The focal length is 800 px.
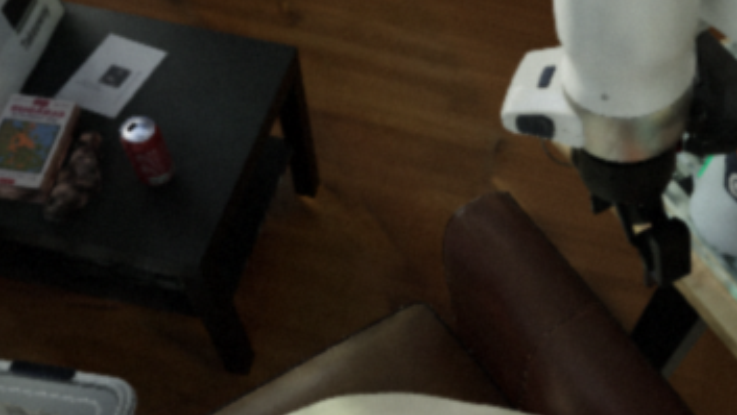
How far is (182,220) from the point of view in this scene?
4.813 feet

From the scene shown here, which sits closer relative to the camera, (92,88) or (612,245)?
(92,88)

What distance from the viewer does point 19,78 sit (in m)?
1.657

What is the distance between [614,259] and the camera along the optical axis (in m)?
1.923

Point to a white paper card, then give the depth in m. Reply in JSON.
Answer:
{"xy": [103, 86], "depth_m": 1.656}

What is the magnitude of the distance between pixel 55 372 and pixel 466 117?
120.9cm

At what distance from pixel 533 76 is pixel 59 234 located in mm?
1105

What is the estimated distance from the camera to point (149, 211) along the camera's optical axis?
1481 mm

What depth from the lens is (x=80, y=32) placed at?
174.9cm

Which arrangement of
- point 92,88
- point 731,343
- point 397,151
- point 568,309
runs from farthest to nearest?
1. point 397,151
2. point 92,88
3. point 568,309
4. point 731,343

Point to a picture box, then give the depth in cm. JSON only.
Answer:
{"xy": [21, 140], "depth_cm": 152.6}

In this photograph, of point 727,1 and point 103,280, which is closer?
point 727,1

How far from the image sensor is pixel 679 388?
67.76 inches

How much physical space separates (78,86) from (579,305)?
3.539 ft

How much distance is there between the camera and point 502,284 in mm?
1154

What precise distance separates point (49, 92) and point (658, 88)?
4.640ft

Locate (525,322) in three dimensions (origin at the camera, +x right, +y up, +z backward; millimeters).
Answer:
(226, -166, -1127)

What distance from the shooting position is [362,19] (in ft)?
7.928

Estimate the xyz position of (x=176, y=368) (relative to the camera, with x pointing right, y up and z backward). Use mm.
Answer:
(-418, -357, -1809)

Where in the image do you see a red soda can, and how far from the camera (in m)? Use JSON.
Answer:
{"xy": [155, 163], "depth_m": 1.459}
